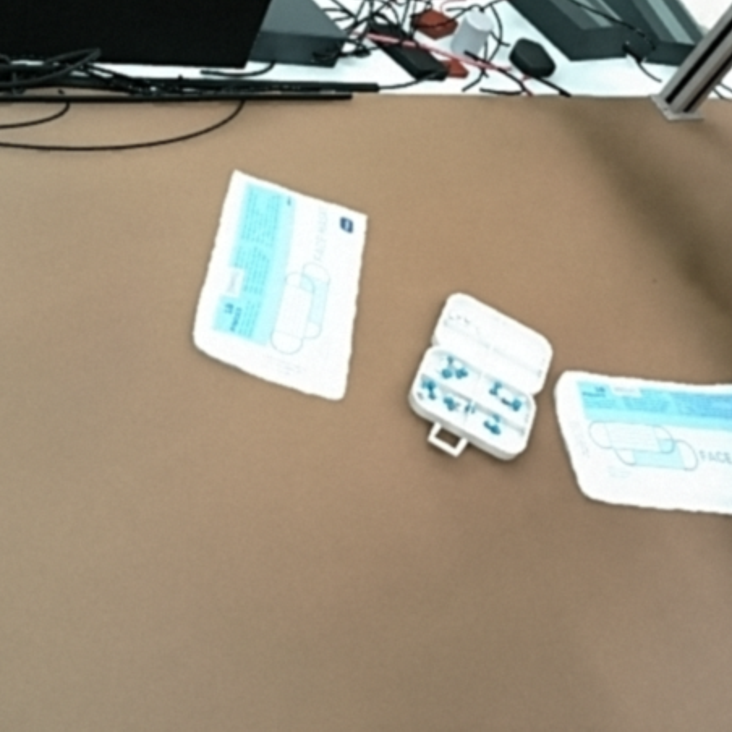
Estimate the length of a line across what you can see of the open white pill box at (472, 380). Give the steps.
Real span ≈ 11.5 cm
Endpoints: (422, 360), (534, 406)
Span in the image = √((534 - 422)² + (406 - 360)²) = 121 px
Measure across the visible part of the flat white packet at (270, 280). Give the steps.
Real span ≈ 14.7 cm
Endpoints: (209, 265), (354, 302)
Span in the image = √((354 - 209)² + (302 - 265)²) = 150 px
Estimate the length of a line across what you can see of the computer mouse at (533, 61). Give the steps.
Real span ≈ 6.4 cm
Endpoints: (515, 43), (549, 77)
Span in the image = √((549 - 515)² + (77 - 43)²) = 48 px
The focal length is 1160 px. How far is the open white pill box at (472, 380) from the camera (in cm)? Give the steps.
Distance = focal length · real span / span in the image = 1160 · 11.5 / 121 = 110.2 cm
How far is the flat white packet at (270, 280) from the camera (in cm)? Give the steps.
Distance = focal length · real span / span in the image = 1160 · 14.7 / 150 = 113.7 cm
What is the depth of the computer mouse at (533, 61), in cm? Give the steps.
Distance = focal length · real span / span in the image = 1160 · 6.4 / 48 = 154.7 cm
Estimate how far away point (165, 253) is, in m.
1.101
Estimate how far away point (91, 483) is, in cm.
91.1
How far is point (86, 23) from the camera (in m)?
1.213
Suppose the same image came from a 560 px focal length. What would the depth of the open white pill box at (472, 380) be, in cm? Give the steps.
Distance = focal length · real span / span in the image = 560 · 11.5 / 121 = 53.2 cm
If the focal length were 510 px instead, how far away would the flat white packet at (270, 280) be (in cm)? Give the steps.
Distance = focal length · real span / span in the image = 510 · 14.7 / 150 = 50.0 cm
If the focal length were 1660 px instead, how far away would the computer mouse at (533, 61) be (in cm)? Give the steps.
Distance = focal length · real span / span in the image = 1660 · 6.4 / 48 = 221.3 cm
